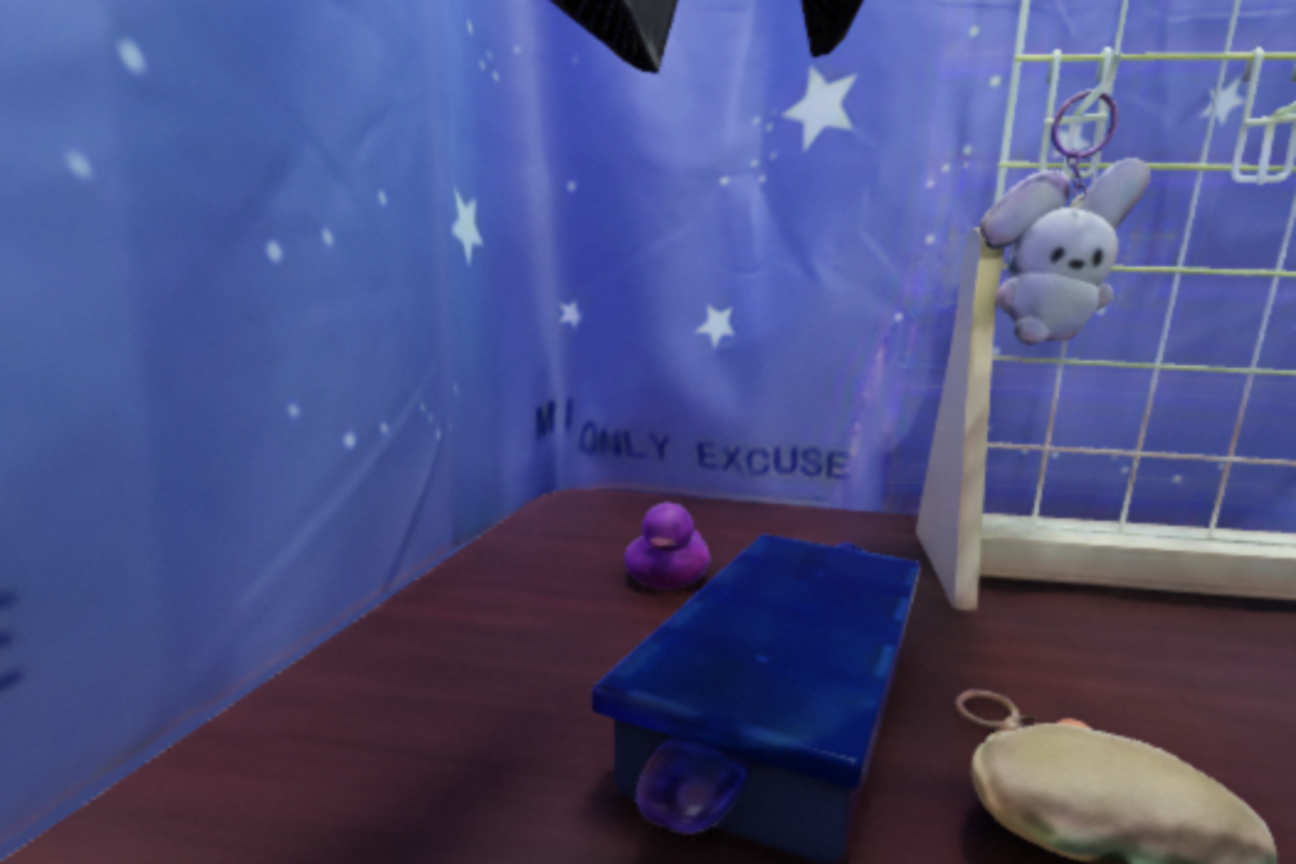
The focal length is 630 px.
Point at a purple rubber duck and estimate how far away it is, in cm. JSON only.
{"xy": [670, 556], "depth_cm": 33.4}
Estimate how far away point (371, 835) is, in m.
0.177
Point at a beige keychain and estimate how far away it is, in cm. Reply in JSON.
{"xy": [1057, 778], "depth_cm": 16.4}
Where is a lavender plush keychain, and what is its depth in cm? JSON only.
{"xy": [1055, 294], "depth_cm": 31.3}
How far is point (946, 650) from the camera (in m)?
0.290
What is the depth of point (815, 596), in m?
0.247
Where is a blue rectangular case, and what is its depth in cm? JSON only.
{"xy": [697, 712], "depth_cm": 17.2}
